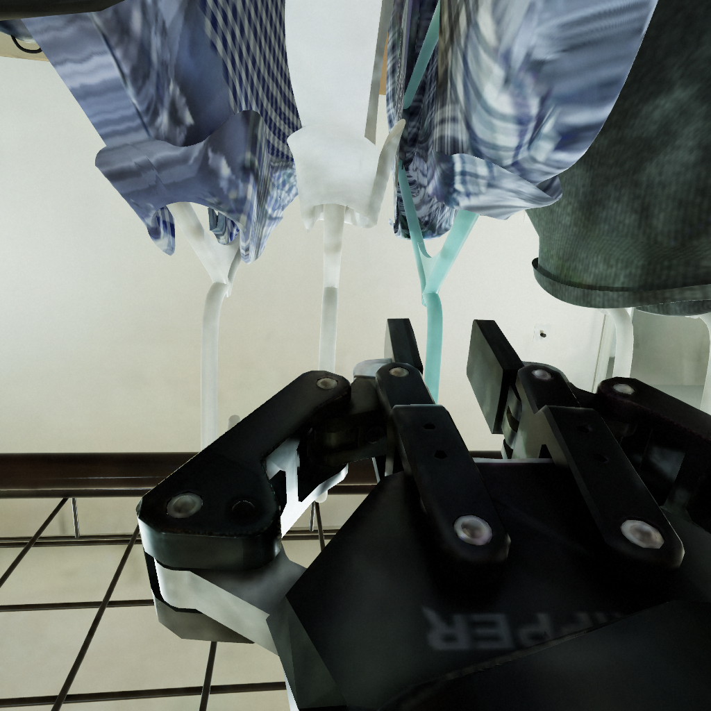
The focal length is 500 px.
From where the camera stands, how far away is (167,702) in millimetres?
1336

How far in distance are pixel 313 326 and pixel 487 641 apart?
1.92 meters

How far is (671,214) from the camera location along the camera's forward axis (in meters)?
0.17

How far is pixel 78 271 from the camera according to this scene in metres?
1.80

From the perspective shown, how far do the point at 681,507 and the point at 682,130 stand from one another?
129mm

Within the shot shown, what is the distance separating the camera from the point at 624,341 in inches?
8.82

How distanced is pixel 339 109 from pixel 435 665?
100 millimetres

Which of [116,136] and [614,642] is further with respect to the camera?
[116,136]

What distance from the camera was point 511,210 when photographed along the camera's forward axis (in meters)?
0.15

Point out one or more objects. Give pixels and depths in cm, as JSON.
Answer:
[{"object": "teal plastic hanger", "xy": [429, 278], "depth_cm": 21.7}, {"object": "white shirt", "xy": [332, 169], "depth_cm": 12.6}, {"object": "clothes rack", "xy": [108, 471], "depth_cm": 22.3}]

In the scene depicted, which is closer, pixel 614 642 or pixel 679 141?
pixel 614 642

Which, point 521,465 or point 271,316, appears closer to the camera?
point 521,465

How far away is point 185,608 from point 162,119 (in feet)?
0.35

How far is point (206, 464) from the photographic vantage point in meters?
0.09

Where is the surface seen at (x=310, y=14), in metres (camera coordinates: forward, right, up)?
(0.082, -0.007, 0.056)

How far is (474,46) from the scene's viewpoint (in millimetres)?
117

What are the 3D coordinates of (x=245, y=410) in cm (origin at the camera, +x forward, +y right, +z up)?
(201.3, -44.1, -22.1)

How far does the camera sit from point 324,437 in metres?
0.12
